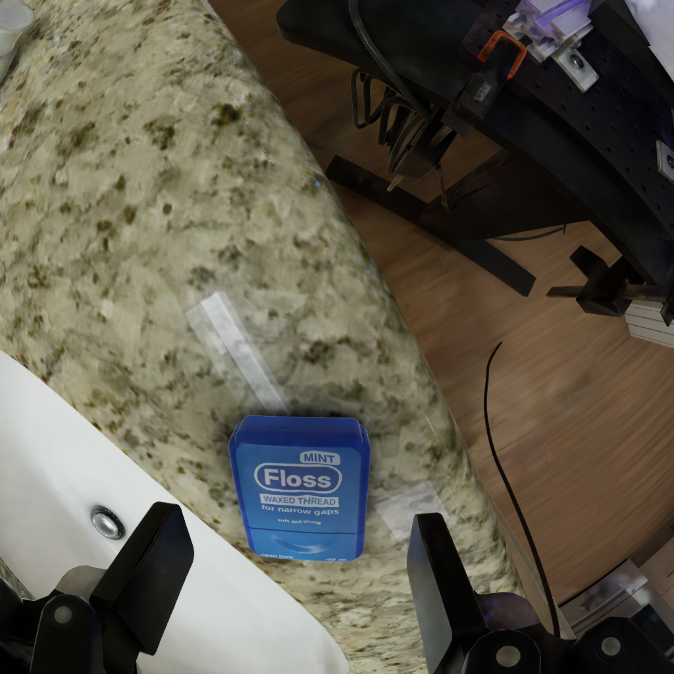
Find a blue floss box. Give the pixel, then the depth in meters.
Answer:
[309, 504], 0.087 meters

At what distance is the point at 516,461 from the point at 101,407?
125.3cm

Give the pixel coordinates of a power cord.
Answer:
(526, 530)

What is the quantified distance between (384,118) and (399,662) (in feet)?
1.445

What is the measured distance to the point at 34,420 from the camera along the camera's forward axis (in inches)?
9.26

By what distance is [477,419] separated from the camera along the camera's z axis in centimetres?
98.9

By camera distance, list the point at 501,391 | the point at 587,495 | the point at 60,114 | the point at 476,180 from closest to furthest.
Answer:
the point at 60,114
the point at 476,180
the point at 501,391
the point at 587,495

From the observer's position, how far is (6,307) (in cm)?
9.3

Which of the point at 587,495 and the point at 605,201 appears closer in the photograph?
the point at 605,201

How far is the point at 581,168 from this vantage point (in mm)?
187

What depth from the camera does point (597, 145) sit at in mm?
171

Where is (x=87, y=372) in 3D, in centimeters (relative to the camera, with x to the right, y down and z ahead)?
(-9.1, 1.3, 9.8)

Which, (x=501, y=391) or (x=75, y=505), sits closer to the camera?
(x=75, y=505)

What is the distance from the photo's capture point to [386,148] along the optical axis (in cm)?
83.7

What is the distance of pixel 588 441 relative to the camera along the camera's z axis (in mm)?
1015

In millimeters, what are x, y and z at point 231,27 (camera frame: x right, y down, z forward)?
(-358, -1050, 741)

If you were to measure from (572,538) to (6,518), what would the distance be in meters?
1.929

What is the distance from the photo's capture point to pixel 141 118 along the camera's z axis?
81 mm

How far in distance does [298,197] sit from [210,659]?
1.555 feet
